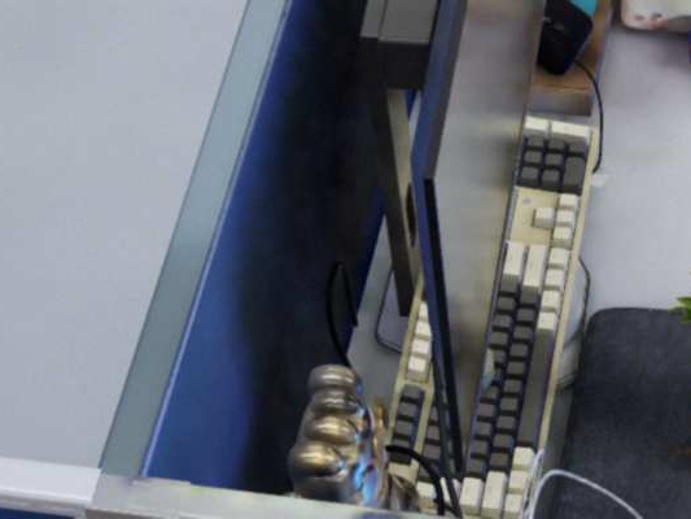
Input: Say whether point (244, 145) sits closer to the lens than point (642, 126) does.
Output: yes
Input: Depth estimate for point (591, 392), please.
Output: That's 8.7 ft.
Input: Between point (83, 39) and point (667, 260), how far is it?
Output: It's about 2.1 ft.
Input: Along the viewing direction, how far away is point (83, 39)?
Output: I'd estimate 9.9 ft.
